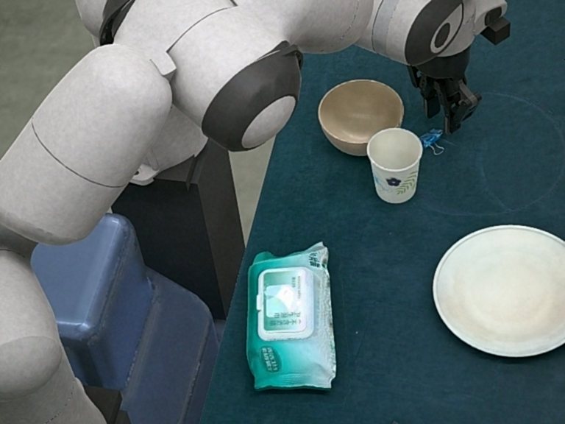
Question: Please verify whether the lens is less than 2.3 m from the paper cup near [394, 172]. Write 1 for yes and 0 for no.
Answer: 1

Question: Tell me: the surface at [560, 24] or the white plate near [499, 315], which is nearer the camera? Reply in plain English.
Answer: Measured from the camera, the closer of the surface at [560, 24] and the white plate near [499, 315] is the white plate near [499, 315].

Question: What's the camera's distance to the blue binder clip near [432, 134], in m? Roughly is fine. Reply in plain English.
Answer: The range from the camera to the blue binder clip near [432, 134] is 1.9 m.

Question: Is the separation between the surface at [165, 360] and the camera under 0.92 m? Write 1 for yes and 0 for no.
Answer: 0

